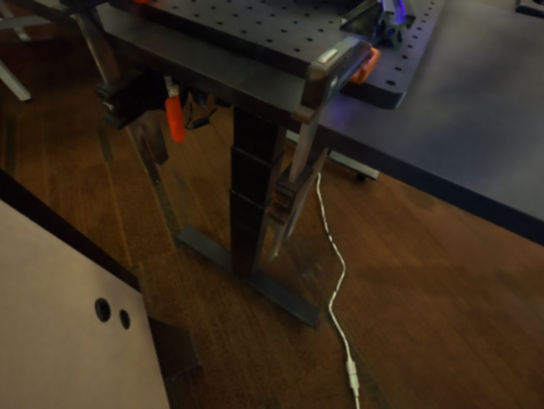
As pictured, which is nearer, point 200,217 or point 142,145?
point 142,145

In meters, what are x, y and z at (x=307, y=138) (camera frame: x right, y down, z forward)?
(0.022, -0.043, 0.153)

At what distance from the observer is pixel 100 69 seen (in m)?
0.206

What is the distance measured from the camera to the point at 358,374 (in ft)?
2.597

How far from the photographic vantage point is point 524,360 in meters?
0.898

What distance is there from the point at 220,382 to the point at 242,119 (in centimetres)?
80.0

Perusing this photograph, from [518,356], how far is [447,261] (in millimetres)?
364

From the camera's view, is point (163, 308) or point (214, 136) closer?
point (163, 308)

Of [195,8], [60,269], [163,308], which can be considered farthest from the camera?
[163,308]

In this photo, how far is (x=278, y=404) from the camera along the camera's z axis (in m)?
0.715

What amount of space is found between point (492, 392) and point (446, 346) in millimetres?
164

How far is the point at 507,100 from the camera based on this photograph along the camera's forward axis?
20.7cm

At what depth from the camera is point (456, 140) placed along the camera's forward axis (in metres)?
0.167

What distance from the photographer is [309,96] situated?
0.406 feet

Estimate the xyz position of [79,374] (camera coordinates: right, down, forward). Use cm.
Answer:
(-12.1, 10.6, 13.6)

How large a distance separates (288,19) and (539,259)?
157.2 cm

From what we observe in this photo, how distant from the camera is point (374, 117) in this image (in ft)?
0.562
